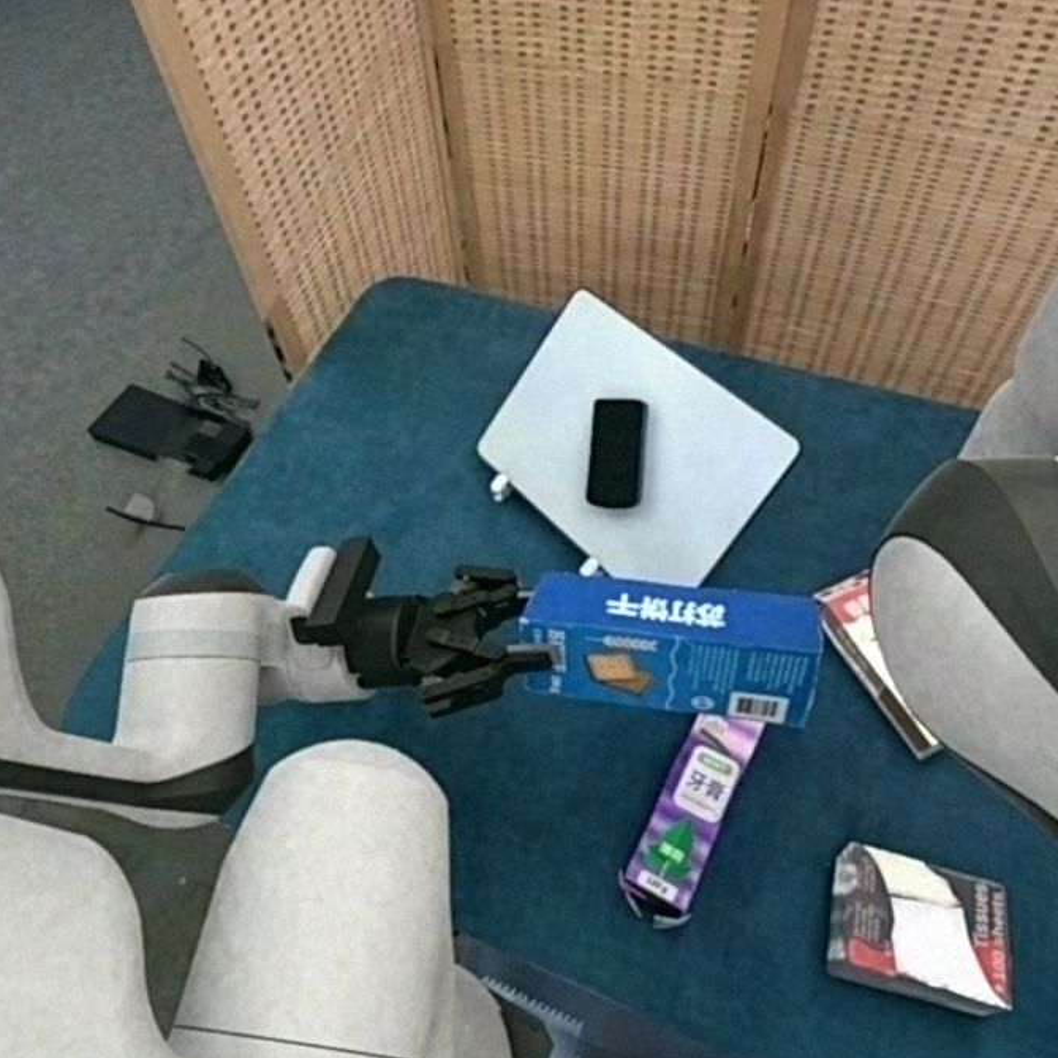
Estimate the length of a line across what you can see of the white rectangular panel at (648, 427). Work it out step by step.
Physical span ~ 22.4 cm
Opposite edges: (569, 540), (694, 363)
Span in the image = sqrt((694 - 569)**2 + (540 - 363)**2) = 217 px
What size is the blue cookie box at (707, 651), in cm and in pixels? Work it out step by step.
Physical span ~ 21.1 cm
Opposite edges: (520, 630), (820, 664)
Span in the image = sqrt((820 - 520)**2 + (664 - 630)**2) = 302 px
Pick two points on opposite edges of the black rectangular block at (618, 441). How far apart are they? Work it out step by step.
Physical span ~ 11.0 cm
Opposite edges: (612, 509), (622, 398)
Span in the image = sqrt((622 - 612)**2 + (509 - 398)**2) = 111 px
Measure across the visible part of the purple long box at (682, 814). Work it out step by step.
Physical span ~ 5.2 cm
Opposite edges: (656, 805), (717, 828)
Span in the image = sqrt((717 - 656)**2 + (828 - 805)**2) = 65 px
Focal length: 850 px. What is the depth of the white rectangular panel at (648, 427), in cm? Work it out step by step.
Depth = focal length * physical span / span in the image = 850 * 22.4 / 217 = 87.7 cm
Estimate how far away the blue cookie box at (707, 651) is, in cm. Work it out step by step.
Depth = focal length * physical span / span in the image = 850 * 21.1 / 302 = 59.4 cm
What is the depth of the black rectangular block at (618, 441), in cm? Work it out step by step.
Depth = focal length * physical span / span in the image = 850 * 11.0 / 111 = 84.2 cm
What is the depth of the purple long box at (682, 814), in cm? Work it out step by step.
Depth = focal length * physical span / span in the image = 850 * 5.2 / 65 = 68.0 cm
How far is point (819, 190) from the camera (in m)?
1.269
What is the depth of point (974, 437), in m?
0.374
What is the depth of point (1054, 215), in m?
1.168
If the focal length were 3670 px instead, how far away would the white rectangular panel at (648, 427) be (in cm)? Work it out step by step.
Depth = focal length * physical span / span in the image = 3670 * 22.4 / 217 = 378.8 cm
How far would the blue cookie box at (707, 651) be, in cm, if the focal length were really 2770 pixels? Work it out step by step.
Depth = focal length * physical span / span in the image = 2770 * 21.1 / 302 = 193.5 cm
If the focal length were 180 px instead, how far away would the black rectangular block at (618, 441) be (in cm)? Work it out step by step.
Depth = focal length * physical span / span in the image = 180 * 11.0 / 111 = 17.8 cm
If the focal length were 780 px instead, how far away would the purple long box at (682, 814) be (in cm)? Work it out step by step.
Depth = focal length * physical span / span in the image = 780 * 5.2 / 65 = 62.4 cm
